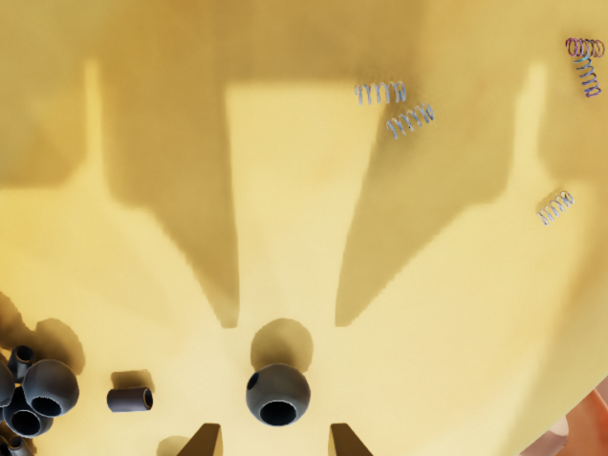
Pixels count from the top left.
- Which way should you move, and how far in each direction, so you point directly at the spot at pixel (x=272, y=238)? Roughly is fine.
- left 0 cm, up 4 cm
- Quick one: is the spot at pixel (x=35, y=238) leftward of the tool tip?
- yep
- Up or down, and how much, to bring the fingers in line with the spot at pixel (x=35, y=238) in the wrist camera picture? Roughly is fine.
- up 4 cm
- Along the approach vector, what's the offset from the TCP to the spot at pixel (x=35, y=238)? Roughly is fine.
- approx. 2 cm
